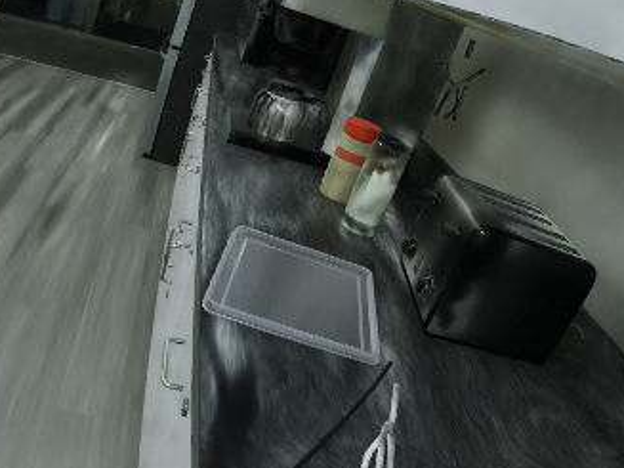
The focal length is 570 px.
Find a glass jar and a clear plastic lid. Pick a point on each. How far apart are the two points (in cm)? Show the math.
Glass jar: at (392, 148), depth ≈ 102.2 cm
Clear plastic lid: at (243, 289), depth ≈ 76.6 cm
Offset across the image ≈ 32.2 cm
Depth offset = 102.2 - 76.6 = 25.6 cm
Distance = sqrt(offset across the image^2 + depth offset^2) = sqrt(32.2^2 + 25.6^2) = 41.1 cm
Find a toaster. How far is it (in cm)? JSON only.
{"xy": [520, 300], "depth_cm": 81.8}
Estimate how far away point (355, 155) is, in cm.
116.4
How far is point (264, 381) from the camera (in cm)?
61.5
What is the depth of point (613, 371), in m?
0.785
